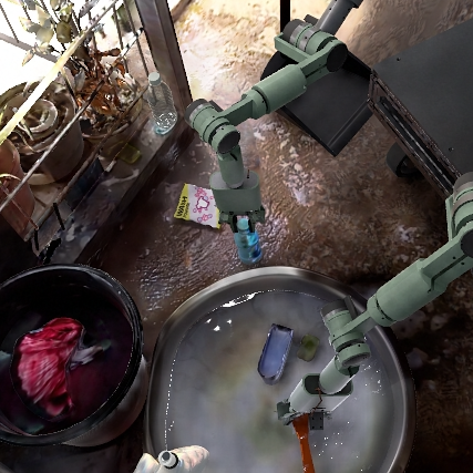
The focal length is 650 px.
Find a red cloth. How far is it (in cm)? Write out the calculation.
Position in the image: (31, 368)
Opposite edges: (29, 409), (72, 319)
Size in pixels = sqrt((72 - 29)**2 + (409 - 319)**2) = 100 px
Actual size ~ 18.2 cm
Depth = focal length * actual size / size in pixels = 650 * 18.2 / 100 = 118.3 cm
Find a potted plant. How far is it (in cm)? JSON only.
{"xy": [30, 0], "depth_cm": 138.7}
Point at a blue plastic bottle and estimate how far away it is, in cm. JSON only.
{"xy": [247, 252], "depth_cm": 154.4}
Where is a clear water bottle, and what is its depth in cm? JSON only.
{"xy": [157, 96], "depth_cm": 158.0}
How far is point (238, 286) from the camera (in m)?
1.427
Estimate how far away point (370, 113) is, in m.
1.798
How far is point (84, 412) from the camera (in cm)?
125.3
